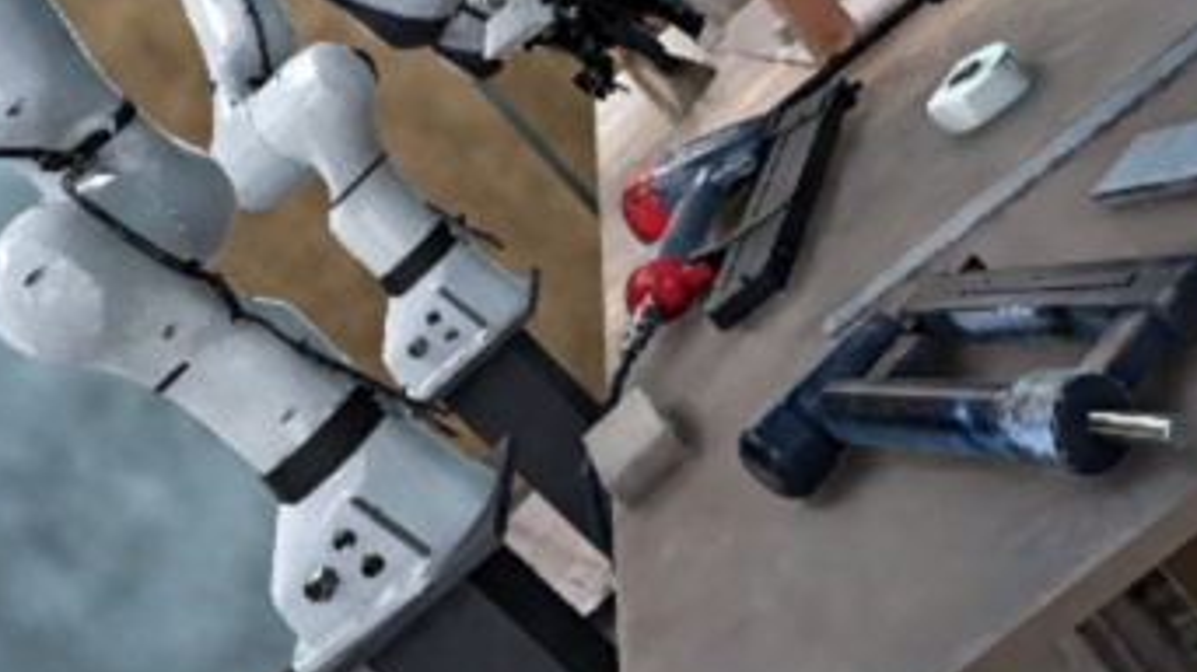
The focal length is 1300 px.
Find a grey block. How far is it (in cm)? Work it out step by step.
Location: (642, 439)
Edges: (602, 479), (668, 419)
Apparent size = sqrt((668 - 602)^2 + (479 - 419)^2) = 89 px
Actual size: about 5.7 cm
Distance = focal length * actual size / apparent size = 1300 * 5.7 / 89 = 83.3 cm
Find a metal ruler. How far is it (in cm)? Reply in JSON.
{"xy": [1125, 92], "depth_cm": 74.7}
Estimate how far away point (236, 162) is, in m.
1.528
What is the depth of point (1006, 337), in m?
0.616
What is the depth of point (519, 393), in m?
1.620
